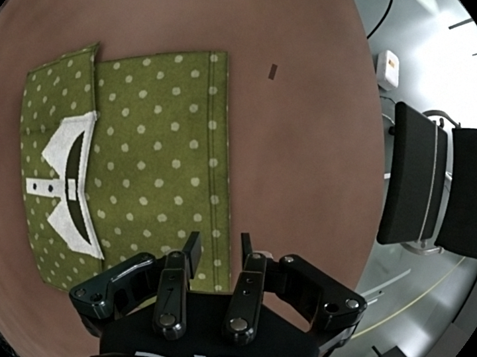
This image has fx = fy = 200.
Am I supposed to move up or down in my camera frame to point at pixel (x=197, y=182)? Up.
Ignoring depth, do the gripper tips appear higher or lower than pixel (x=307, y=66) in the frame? Lower.
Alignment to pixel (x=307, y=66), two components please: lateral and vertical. Right: 9.3 cm / up: 17.4 cm.
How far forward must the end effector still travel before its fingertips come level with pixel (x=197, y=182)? 3.7 cm.
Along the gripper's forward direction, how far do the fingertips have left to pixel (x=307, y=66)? 5.4 cm.
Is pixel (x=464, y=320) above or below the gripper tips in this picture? Below.
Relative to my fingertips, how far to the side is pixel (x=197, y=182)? Left: 2.5 cm.
